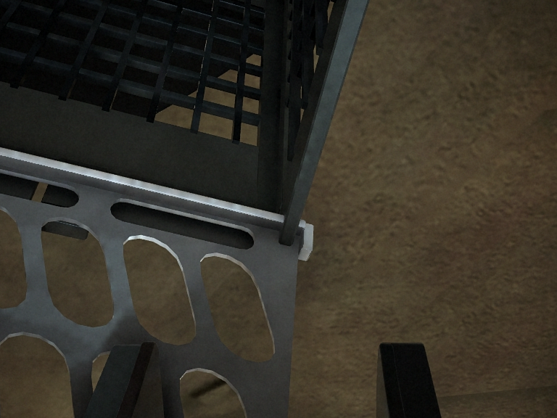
How far back from the lens is the grey dishwasher cutlery basket at (194,200)? Give it in centimetres. Digits only.
17.0

What distance is the spot at pixel (220,355) from the camera at? Give it in centimetres. Digits only.
15.2

Which is farther away in this picture, the spot at pixel (186,8) or the spot at pixel (340,328)?
spot at pixel (340,328)

In terms of distance to the camera, which is greater: the spot at pixel (249,237) or the spot at pixel (360,236)?
spot at pixel (360,236)

how far away is the spot at pixel (221,72) from the camera in this shot
Give it in centimetres. Digits only.
32.0

